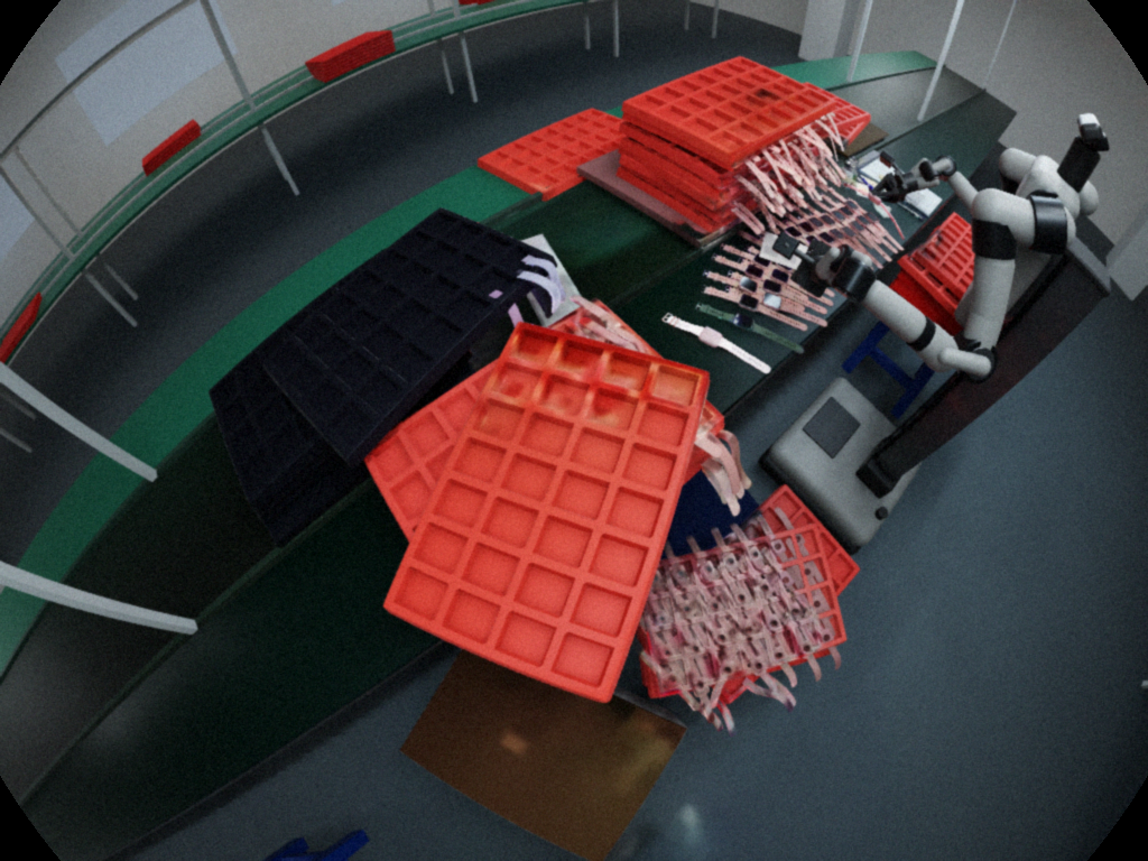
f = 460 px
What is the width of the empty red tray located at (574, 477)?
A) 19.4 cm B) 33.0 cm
B)
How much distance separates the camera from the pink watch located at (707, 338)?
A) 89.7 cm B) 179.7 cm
A)
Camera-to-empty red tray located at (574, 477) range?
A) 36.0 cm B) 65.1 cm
B)
